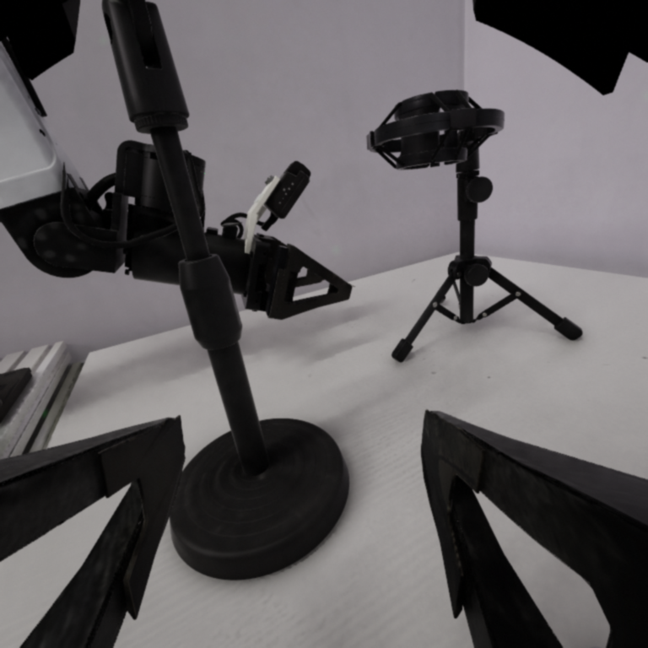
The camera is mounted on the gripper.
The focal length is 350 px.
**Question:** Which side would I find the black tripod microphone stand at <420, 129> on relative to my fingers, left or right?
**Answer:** right

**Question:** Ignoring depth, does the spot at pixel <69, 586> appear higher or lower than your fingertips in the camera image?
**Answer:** lower

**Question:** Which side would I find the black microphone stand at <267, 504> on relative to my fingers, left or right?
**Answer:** left

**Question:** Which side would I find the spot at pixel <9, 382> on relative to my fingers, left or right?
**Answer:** left

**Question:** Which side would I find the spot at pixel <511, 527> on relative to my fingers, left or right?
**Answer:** right

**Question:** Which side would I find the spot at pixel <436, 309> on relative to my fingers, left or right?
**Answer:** right

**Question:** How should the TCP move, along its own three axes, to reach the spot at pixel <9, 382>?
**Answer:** 33.9 cm to the left, then 10.8 cm down, then 26.1 cm forward

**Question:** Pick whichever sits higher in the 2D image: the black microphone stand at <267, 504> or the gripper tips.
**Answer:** the gripper tips

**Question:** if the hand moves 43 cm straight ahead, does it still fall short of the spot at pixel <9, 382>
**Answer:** no

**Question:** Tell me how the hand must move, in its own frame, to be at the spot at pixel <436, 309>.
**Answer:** 12.2 cm to the right, then 2.6 cm down, then 26.4 cm forward

